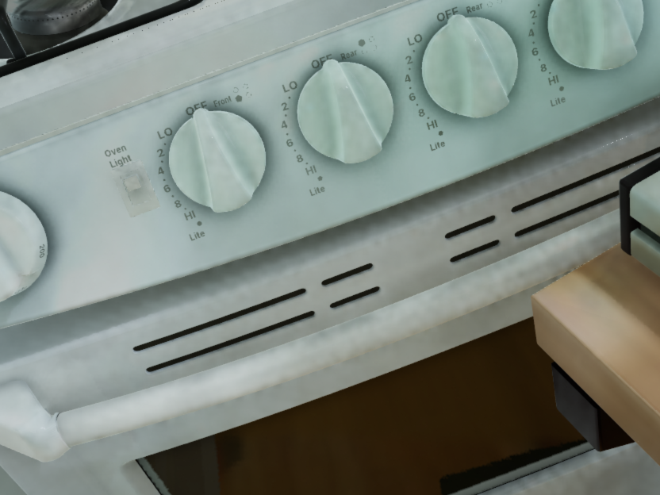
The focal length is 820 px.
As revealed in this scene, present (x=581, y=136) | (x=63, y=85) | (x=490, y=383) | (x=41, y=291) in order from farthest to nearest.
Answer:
(x=490, y=383) > (x=581, y=136) > (x=41, y=291) > (x=63, y=85)

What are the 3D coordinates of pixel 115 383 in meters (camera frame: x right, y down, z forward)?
(-0.135, 0.085, 0.514)

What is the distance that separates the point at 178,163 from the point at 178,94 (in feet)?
0.12

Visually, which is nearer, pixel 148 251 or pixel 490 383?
pixel 148 251

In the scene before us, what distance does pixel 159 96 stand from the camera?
0.43 m

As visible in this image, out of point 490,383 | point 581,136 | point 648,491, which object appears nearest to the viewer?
point 581,136

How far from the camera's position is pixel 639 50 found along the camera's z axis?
0.46m

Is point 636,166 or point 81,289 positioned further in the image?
point 636,166

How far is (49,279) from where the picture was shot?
1.472ft

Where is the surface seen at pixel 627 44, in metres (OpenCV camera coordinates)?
(0.152, -0.103, 0.425)

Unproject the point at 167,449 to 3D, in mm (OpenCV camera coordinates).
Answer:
(-112, 139, 565)

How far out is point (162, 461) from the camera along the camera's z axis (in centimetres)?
58.5

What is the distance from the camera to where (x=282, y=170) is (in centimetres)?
44.8

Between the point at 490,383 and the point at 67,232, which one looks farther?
the point at 490,383

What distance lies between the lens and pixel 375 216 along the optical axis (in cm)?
49.7

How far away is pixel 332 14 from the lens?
1.411ft

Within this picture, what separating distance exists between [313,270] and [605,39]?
0.663 ft

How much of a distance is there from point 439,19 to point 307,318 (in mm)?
195

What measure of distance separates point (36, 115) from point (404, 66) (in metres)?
0.20

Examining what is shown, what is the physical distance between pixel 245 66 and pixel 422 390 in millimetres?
286

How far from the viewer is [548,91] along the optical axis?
45.6cm

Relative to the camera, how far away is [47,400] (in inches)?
20.25

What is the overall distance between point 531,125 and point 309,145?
0.406 feet
